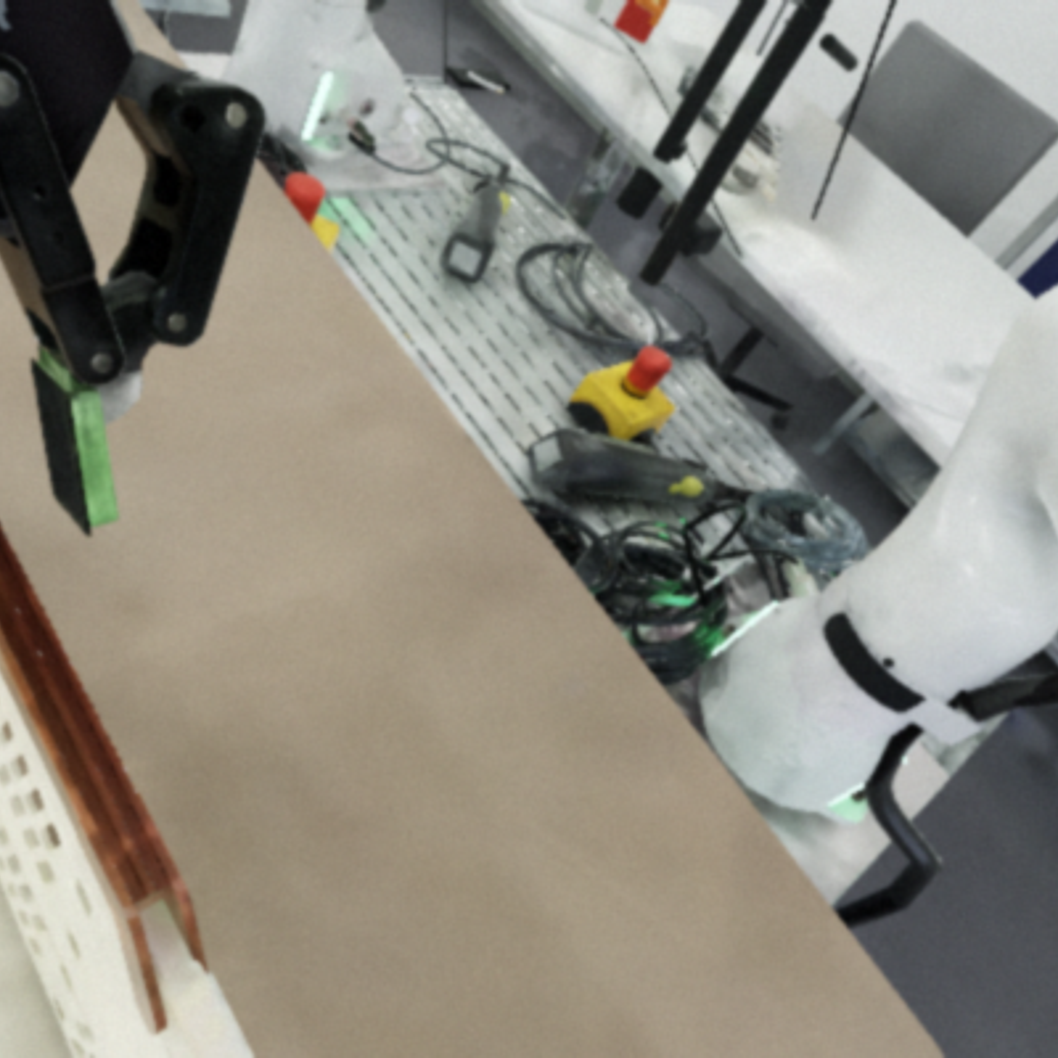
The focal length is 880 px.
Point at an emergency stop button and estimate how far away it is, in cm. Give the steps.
Pixel: (599, 398)
Edge pixels: (583, 378), (674, 406)
Apparent size = sqrt((674 - 583)^2 + (406 - 378)^2) = 95 px
Actual size: about 9.9 cm
Depth = focal length * actual size / apparent size = 880 * 9.9 / 95 = 91.7 cm
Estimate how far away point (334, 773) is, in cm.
43.8
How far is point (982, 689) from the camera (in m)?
0.557
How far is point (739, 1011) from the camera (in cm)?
44.6
